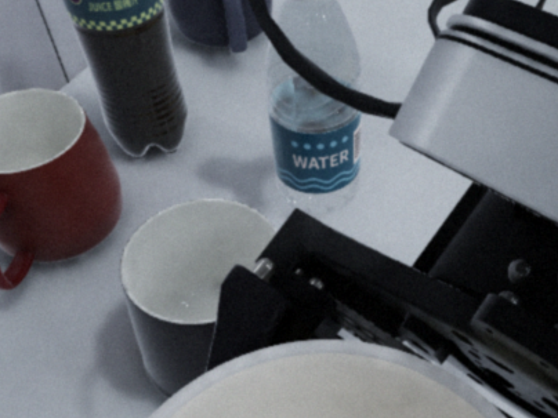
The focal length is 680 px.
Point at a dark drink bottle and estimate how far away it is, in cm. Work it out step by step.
Position in the image: (126, 43)
Edge pixels: (81, 47), (169, 28)
Span in the image = √((169 - 81)² + (47 - 28)²) = 90 px
True span ≈ 5.8 cm
Distance = focal length × true span / span in the image = 680 × 5.8 / 90 = 43.8 cm
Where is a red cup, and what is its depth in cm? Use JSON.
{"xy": [26, 182], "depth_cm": 39.7}
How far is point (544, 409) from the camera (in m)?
0.171
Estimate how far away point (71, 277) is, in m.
0.449
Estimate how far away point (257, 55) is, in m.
0.603
